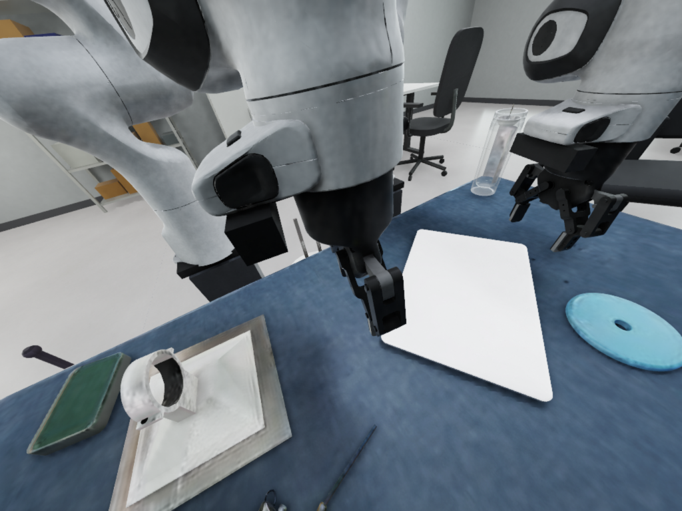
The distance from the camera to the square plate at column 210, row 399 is twenty-eight centimetres.
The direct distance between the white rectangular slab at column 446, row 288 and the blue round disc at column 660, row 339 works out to twenty-five centimetres.
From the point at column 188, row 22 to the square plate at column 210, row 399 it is thirty-six centimetres.
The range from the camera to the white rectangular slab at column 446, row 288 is thirty-seven centimetres.
